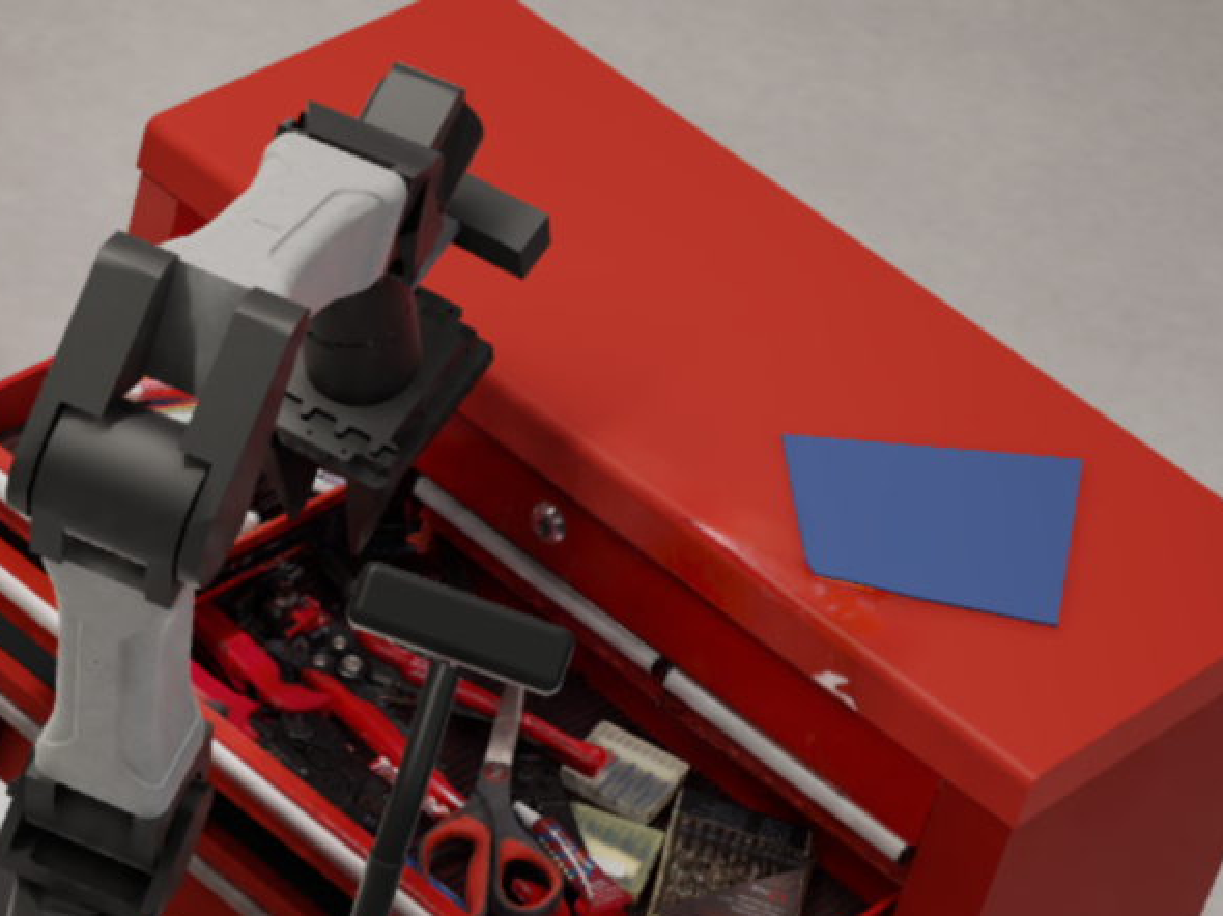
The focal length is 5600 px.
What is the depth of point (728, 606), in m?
2.740
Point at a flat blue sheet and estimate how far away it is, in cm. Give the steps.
Position in the image: (1014, 562)
Edges: (796, 518), (1069, 542)
Apparent span = sqrt((1069 - 796)^2 + (542 - 518)^2) = 274 px
Real span: about 14.2 cm
Distance from the camera = focal length * real span / apparent span = 5600 * 14.2 / 274 = 290.2 cm
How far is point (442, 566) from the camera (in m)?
2.891
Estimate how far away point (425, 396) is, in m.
2.676
